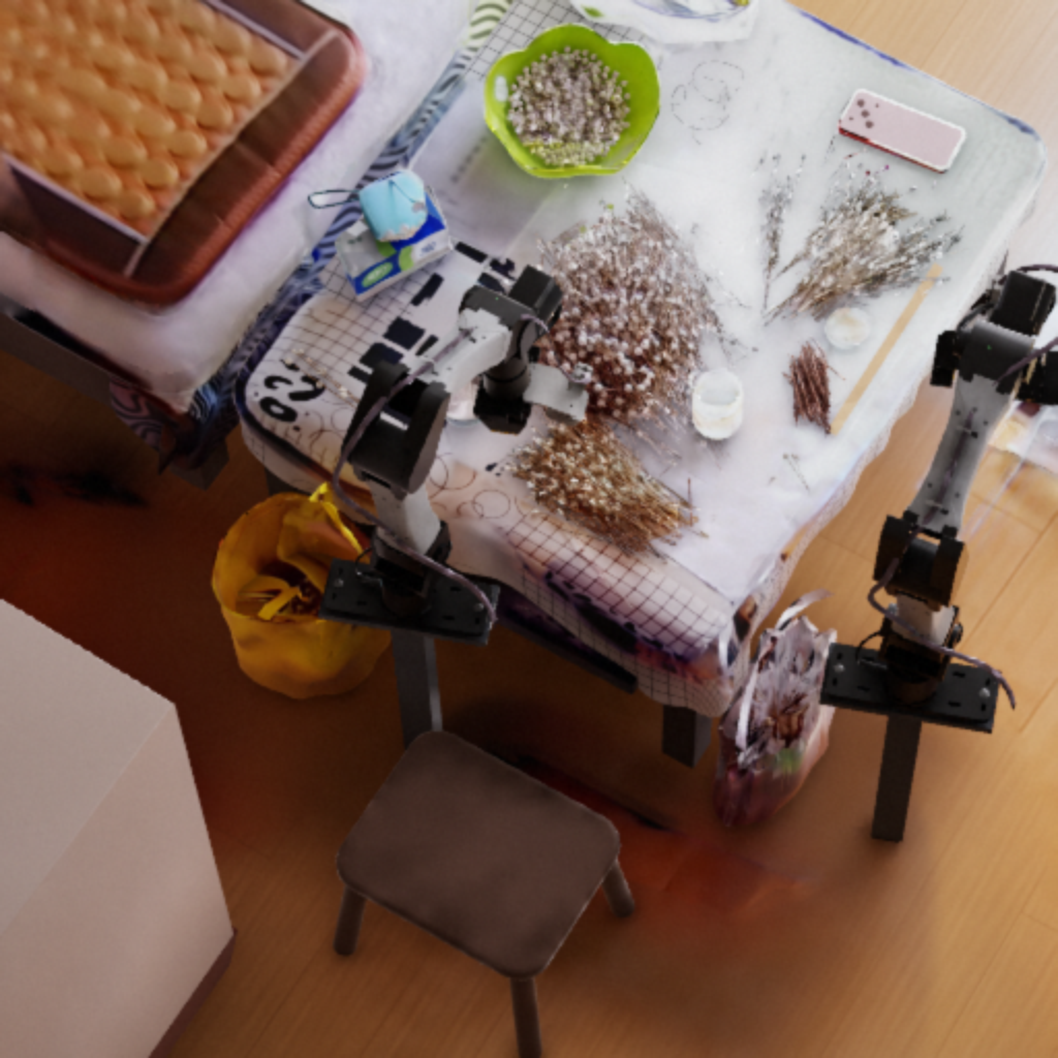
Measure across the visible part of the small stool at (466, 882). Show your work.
Actual span ≈ 29.9 cm
Opposite edges: (357, 821), (564, 938)
Span in the image = √((564 - 357)² + (938 - 821)²) = 238 px
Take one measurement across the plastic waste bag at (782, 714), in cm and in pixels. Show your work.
Actual span ≈ 28.7 cm
Opposite edges: (728, 826), (822, 632)
Span in the image = √((822 - 728)² + (826 - 632)²) = 216 px
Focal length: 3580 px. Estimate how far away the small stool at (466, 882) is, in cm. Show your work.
Depth = focal length · actual span / span in the image = 3580 · 29.9 / 238 = 449.8 cm
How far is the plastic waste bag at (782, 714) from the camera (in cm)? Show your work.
Depth = focal length · actual span / span in the image = 3580 · 28.7 / 216 = 475.7 cm
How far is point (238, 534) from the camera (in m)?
4.561
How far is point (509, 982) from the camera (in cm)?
439.3
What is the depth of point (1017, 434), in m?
4.947
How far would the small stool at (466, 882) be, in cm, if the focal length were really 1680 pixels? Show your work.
Depth = focal length · actual span / span in the image = 1680 · 29.9 / 238 = 211.1 cm
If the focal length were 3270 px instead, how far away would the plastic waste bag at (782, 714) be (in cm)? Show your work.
Depth = focal length · actual span / span in the image = 3270 · 28.7 / 216 = 434.5 cm
